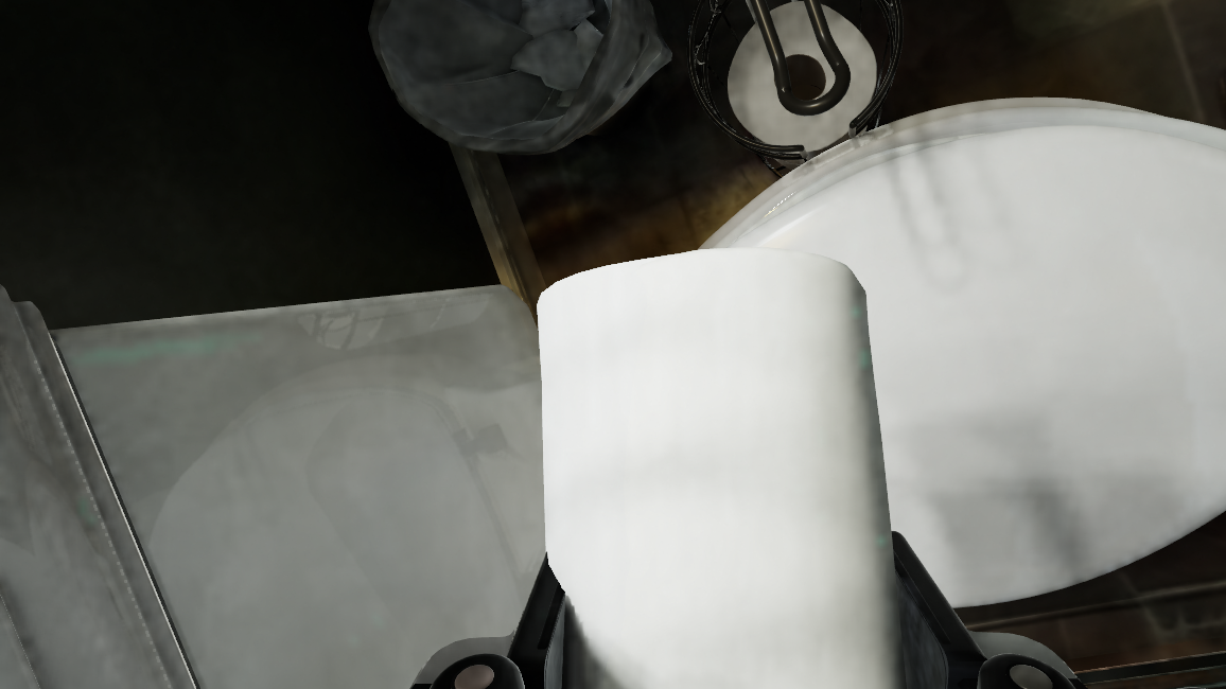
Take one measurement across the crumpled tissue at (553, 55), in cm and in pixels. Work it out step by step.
True span ≈ 6.6 cm
Endpoints: (541, 80), (566, 29)
Span in pixels = sqrt((566 - 541)^2 + (80 - 29)^2) = 57 px
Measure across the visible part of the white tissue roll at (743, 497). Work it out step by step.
True span ≈ 6.0 cm
Endpoints: (545, 513), (886, 487)
Span in pixels = sqrt((886 - 545)^2 + (513 - 487)^2) = 342 px
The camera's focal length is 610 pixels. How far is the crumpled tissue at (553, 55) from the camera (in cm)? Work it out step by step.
Distance = focal length * true span / span in pixels = 610 * 6.6 / 57 = 70.6 cm
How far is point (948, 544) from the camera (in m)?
0.441
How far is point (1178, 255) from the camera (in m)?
0.379
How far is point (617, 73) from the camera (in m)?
0.625
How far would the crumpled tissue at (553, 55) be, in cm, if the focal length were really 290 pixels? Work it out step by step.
Distance = focal length * true span / span in pixels = 290 * 6.6 / 57 = 33.6 cm
